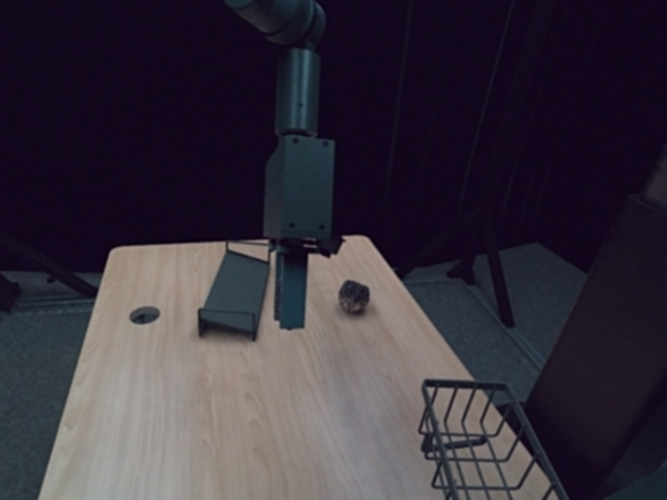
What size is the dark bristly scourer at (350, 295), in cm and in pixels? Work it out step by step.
Physical span ≈ 5.9 cm
Edges: (338, 292), (368, 301)
Apparent span = √((368 - 338)² + (301 - 292)²) = 31 px
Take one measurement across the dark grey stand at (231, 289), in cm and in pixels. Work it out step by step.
Physical span ≈ 9.7 cm
Edges: (212, 285), (264, 296)
Apparent span = √((264 - 212)² + (296 - 285)²) = 53 px
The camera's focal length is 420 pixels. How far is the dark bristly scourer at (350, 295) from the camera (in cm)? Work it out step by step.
Distance = focal length × physical span / apparent span = 420 × 5.9 / 31 = 79.9 cm
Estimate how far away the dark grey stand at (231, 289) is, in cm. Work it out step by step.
Distance = focal length × physical span / apparent span = 420 × 9.7 / 53 = 76.9 cm
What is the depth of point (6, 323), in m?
1.567
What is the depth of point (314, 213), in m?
0.363
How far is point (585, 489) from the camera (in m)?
0.552
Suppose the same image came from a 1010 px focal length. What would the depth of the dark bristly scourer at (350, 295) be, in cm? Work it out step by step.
Distance = focal length × physical span / apparent span = 1010 × 5.9 / 31 = 192.2 cm
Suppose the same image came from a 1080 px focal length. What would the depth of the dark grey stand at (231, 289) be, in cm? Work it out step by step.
Distance = focal length × physical span / apparent span = 1080 × 9.7 / 53 = 197.7 cm
